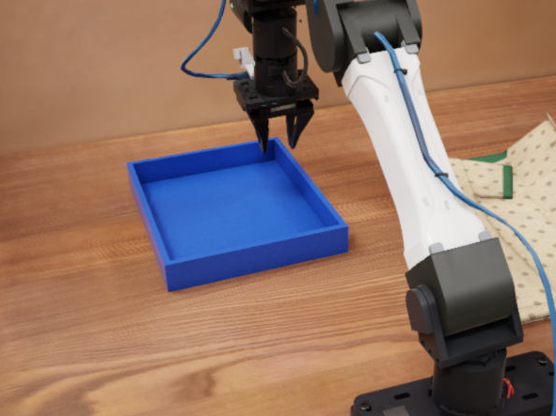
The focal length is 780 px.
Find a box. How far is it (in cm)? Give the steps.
Location: (199, 193)
Endpoints: (145, 228), (318, 189)
Apparent size = sqrt((318 - 145)^2 + (228 - 189)^2) = 177 px
True size ≈ 23.6 cm
Depth = focal length * true size / apparent size = 780 * 23.6 / 177 = 104.0 cm
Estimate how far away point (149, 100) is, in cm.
128.1
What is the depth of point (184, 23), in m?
1.24
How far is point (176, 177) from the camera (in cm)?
116.4
